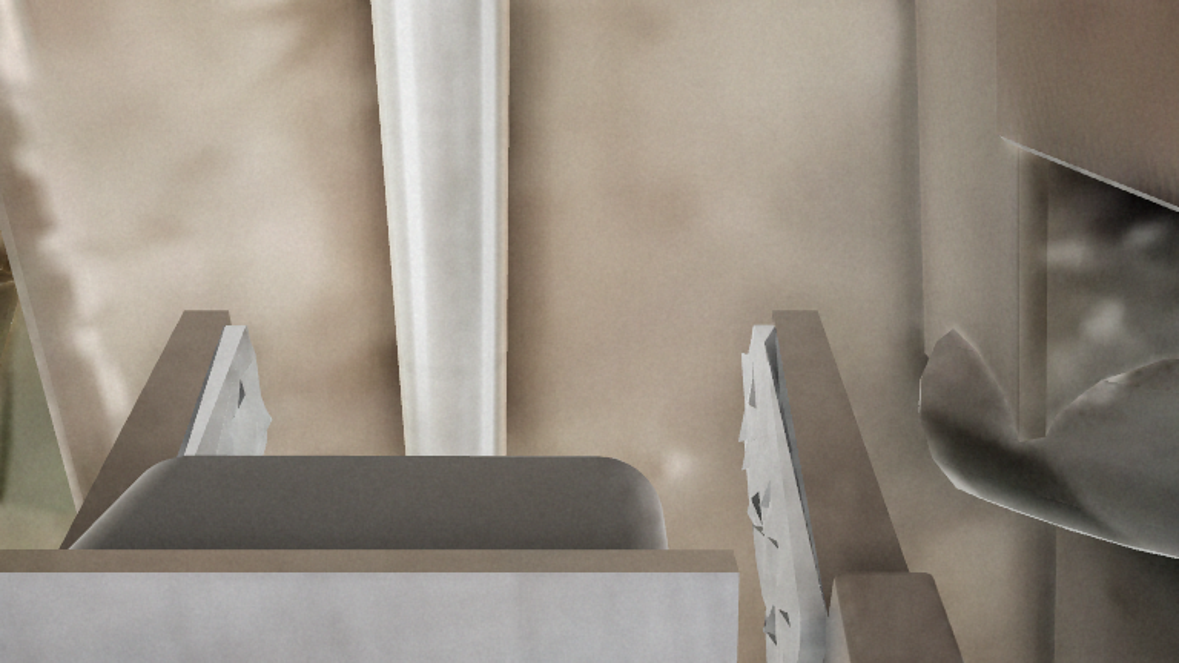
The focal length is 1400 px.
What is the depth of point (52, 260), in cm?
14.8
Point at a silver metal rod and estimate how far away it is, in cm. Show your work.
Pixel: (436, 188)
Edge pixels: (388, 227), (508, 227)
Span in the image = 508 − 388 = 120 px
Actual span ≈ 1.2 cm
Depth = focal length × actual span ÷ span in the image = 1400 × 1.2 ÷ 120 = 14.0 cm
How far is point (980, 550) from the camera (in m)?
0.19
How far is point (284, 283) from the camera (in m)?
0.15
